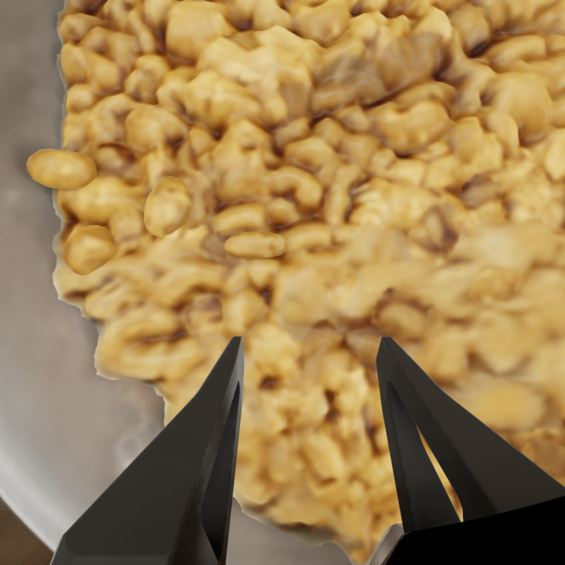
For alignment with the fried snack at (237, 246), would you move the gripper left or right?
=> left
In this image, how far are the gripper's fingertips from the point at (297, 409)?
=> 7.7 cm
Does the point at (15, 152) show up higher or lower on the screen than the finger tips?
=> higher
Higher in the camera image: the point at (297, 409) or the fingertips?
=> the fingertips
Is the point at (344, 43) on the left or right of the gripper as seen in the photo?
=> right
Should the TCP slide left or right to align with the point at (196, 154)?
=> left
